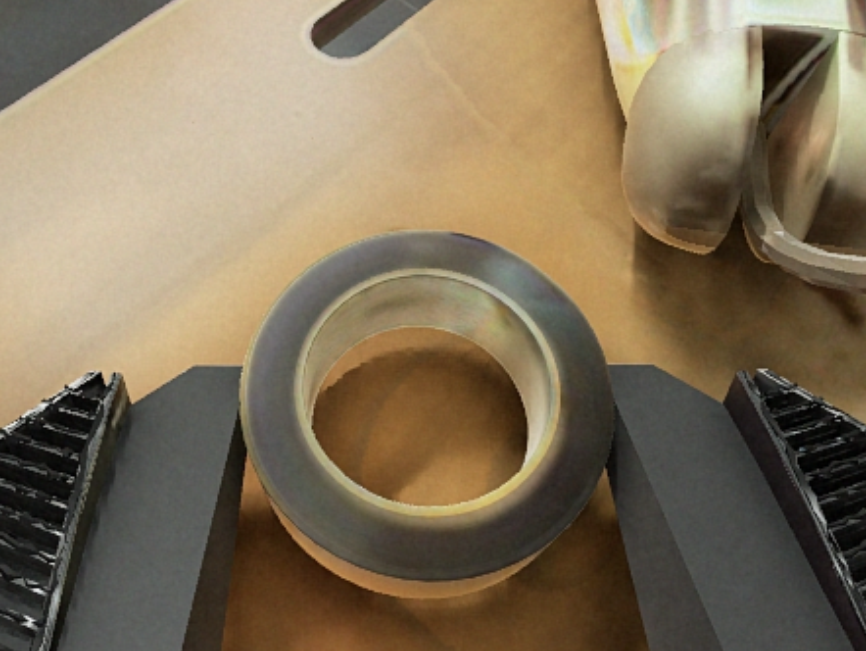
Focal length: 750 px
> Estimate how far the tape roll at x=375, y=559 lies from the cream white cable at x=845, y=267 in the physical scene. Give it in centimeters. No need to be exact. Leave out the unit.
8
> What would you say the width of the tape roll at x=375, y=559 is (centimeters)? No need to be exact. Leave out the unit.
6
